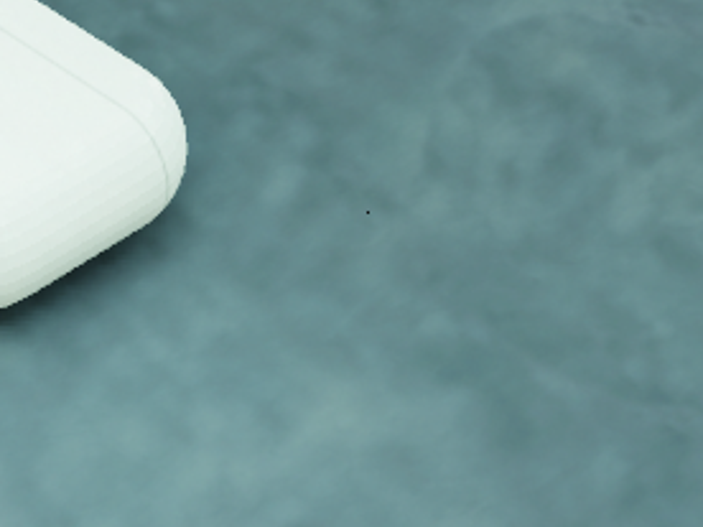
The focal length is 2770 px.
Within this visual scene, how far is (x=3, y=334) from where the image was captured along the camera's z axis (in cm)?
40.0

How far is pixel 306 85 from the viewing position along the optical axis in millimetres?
439

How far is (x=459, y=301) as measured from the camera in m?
0.408

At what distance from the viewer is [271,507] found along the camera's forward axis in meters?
0.380

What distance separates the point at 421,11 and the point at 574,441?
9.2cm

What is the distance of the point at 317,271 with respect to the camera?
0.411 meters

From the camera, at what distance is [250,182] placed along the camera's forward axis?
423mm

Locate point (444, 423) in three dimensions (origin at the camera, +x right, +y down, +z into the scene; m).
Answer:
(0.013, 0.023, 0.391)

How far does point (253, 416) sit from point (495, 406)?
1.36 inches

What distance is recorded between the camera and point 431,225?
16.47 inches

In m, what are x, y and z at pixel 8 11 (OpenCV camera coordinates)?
(-0.051, -0.038, 0.415)

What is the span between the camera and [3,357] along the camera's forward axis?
0.397 metres

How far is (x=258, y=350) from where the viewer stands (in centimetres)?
40.0

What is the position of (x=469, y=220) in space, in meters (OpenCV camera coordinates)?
(0.018, -0.007, 0.419)
